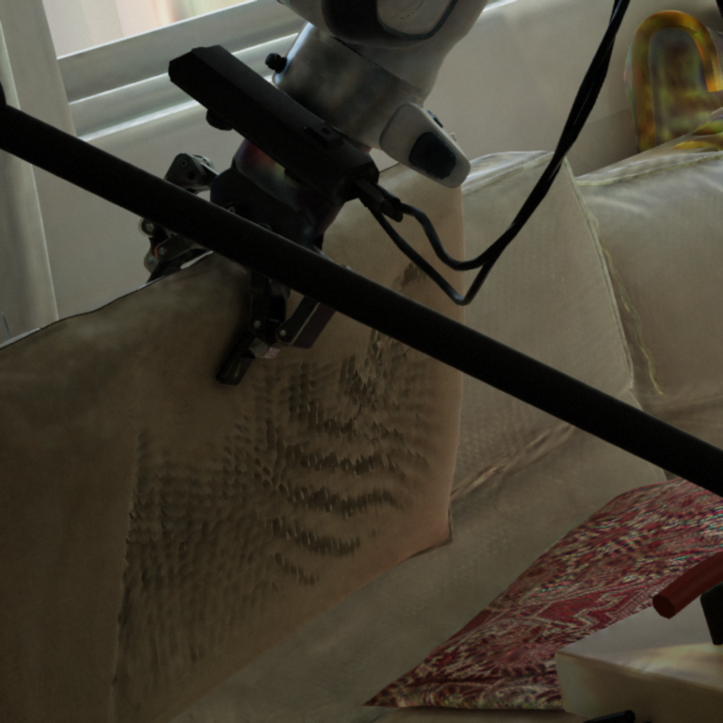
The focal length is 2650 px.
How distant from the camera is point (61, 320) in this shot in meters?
1.57

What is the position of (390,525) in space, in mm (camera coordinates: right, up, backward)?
(20, -115, -1858)

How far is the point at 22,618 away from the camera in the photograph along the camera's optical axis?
155.7cm

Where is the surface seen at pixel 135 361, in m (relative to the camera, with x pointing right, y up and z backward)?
(-0.135, 0.000, -1.578)

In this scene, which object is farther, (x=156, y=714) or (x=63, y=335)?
(x=156, y=714)

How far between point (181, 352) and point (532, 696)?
0.37m

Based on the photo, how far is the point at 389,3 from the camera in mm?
1513

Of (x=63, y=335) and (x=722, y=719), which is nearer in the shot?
(x=722, y=719)

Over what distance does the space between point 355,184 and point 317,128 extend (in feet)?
0.14

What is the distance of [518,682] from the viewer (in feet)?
5.98

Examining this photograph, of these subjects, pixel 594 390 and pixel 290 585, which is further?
pixel 290 585

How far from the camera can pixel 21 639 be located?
5.121 feet

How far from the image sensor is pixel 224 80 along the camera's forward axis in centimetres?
156.2

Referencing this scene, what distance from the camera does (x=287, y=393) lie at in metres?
1.70

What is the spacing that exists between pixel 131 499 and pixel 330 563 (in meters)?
0.23

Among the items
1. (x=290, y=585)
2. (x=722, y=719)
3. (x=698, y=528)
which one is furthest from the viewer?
(x=698, y=528)

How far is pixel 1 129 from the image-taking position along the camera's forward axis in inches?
33.07

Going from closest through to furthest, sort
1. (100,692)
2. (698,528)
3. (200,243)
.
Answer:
(200,243)
(100,692)
(698,528)

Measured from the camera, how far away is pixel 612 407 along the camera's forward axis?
0.84 meters

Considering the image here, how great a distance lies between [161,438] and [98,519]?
0.07 metres

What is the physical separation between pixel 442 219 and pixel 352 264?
126 millimetres

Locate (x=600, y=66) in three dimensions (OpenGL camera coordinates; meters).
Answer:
(0.122, 0.151, -1.354)

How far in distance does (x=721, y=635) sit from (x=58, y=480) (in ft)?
1.80
